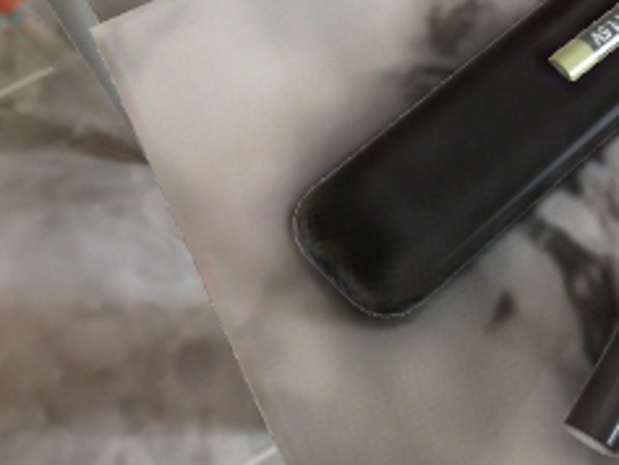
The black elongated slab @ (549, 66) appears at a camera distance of 202 millimeters.
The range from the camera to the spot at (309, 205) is 199 millimeters.
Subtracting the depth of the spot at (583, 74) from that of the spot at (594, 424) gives -28 millimeters.
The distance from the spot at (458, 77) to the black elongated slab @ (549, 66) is 24 millimeters.
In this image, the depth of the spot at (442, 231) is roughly 191 millimeters.
